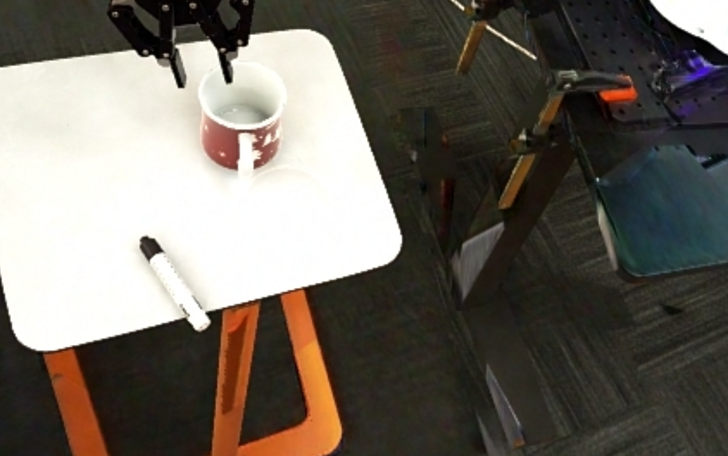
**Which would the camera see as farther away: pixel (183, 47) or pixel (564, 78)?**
pixel (183, 47)

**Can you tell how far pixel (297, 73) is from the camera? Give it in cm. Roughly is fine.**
~107 centimeters

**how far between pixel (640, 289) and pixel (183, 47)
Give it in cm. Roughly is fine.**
~111 centimeters

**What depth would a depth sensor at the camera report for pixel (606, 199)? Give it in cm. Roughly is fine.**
~85 centimeters

